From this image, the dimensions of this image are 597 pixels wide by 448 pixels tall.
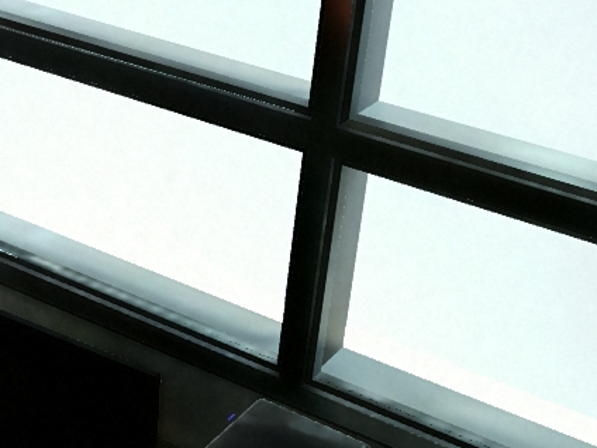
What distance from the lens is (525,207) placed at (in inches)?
74.05

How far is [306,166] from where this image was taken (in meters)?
2.05

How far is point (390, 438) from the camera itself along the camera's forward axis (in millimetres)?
2175

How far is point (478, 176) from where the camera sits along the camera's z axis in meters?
1.90

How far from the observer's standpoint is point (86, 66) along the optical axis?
2.21 meters

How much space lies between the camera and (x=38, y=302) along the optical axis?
8.311 ft

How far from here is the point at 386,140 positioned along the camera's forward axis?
1970mm

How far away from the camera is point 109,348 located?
97.48 inches

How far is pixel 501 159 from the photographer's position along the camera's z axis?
6.254 ft
